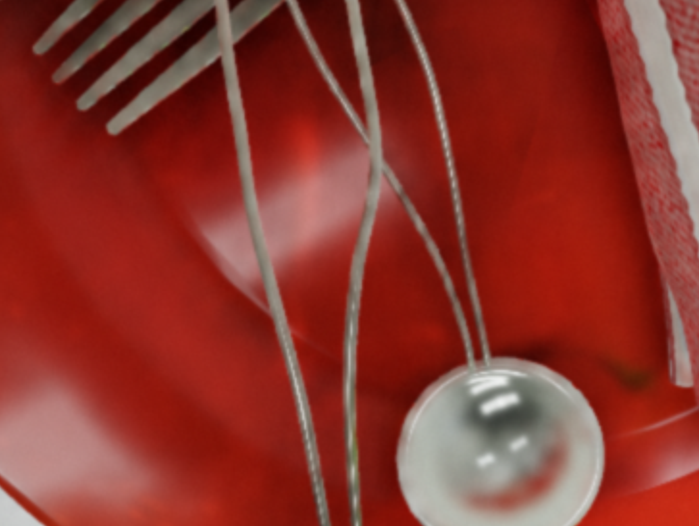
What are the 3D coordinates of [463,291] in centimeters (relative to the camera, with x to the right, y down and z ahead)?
(2.0, 0.5, 11.0)

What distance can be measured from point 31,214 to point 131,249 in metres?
0.02

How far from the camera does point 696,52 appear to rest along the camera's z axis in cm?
7.9

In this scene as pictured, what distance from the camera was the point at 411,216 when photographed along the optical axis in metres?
0.10

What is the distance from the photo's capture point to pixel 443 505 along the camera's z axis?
0.336ft

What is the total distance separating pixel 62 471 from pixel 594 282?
9.8 centimetres

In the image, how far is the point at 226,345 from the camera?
4.16 inches

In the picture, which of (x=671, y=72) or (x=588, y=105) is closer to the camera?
(x=671, y=72)

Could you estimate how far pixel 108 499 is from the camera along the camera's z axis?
0.311 ft

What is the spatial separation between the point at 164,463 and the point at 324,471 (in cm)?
2.7

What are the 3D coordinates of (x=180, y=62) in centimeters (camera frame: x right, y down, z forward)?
(-2.5, -3.0, 9.1)

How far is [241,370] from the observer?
0.10 meters

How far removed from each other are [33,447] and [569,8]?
0.379 ft

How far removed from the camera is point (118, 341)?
95 millimetres

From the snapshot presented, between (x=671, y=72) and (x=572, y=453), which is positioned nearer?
(x=671, y=72)

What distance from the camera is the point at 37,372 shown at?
0.09 meters
